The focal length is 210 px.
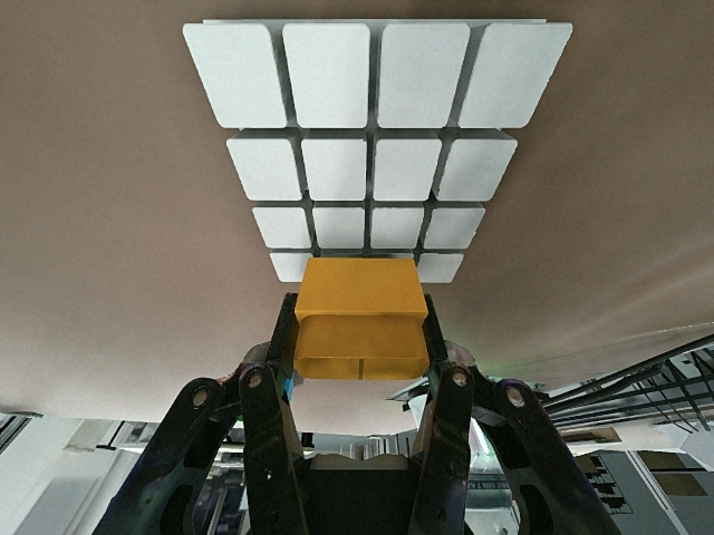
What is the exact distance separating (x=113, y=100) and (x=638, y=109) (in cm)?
24.9

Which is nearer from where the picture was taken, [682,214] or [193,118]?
[193,118]

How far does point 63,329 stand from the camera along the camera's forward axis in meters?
0.26

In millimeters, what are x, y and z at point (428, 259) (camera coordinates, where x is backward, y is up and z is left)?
(-137, 5, -46)

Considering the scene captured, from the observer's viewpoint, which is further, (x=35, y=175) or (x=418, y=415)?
(x=418, y=415)

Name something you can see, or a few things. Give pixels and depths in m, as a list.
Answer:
- yellow block (349, 318): 0.099 m

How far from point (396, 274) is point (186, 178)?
0.445 feet

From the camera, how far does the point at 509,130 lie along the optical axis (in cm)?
10.8

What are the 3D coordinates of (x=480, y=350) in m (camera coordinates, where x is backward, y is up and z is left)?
(-0.294, -0.114, -0.169)

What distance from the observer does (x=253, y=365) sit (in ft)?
0.28

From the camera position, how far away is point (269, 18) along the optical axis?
0.271ft

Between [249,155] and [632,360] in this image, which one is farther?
[632,360]

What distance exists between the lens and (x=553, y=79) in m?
0.09

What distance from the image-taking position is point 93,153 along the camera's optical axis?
0.12m

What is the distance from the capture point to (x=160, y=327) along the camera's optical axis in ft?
0.84

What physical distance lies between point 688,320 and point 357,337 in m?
0.38

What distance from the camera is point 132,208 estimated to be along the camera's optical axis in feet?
0.47

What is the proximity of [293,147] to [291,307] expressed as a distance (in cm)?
7.3
